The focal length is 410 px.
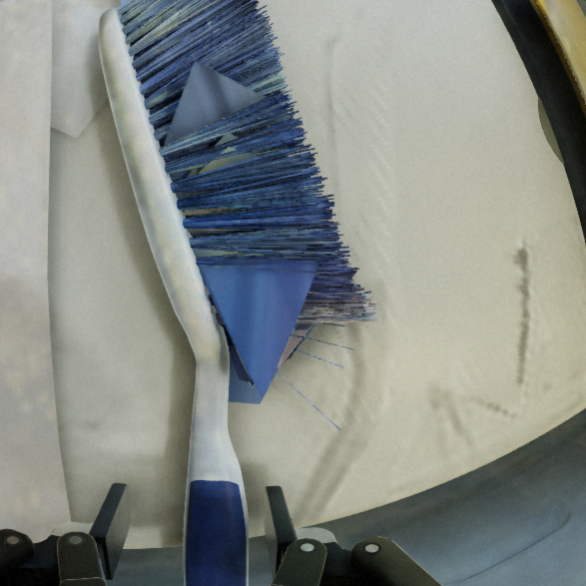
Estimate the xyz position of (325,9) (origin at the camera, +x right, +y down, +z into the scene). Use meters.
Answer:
(0.023, -0.145, 0.181)

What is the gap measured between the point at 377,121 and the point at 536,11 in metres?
0.183

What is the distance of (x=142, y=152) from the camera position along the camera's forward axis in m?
0.128

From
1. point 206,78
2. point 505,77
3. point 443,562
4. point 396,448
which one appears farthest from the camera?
point 443,562

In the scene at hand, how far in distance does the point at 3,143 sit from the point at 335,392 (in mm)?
182

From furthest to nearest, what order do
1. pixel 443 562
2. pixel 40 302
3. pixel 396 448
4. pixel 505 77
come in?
pixel 443 562
pixel 505 77
pixel 396 448
pixel 40 302

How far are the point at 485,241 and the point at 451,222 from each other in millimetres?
21

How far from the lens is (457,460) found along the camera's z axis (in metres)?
0.182

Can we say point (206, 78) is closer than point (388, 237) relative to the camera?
Yes

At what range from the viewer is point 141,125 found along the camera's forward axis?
12.8 cm

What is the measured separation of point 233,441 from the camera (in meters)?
0.164

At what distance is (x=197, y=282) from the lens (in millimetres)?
132

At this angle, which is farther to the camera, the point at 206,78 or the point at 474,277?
the point at 474,277

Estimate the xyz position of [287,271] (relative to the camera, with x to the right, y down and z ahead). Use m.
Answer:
(-0.002, -0.007, 0.133)

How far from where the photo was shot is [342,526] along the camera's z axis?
0.308 metres

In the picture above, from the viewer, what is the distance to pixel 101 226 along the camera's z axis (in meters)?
0.159

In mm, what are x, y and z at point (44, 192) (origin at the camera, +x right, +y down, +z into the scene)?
(-104, -40, 148)

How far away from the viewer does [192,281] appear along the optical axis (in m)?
0.132

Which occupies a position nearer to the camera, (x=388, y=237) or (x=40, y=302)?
(x=40, y=302)

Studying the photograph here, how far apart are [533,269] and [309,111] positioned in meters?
0.139

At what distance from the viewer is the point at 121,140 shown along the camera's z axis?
133mm

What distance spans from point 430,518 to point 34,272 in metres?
0.328

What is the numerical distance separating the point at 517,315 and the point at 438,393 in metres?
0.056
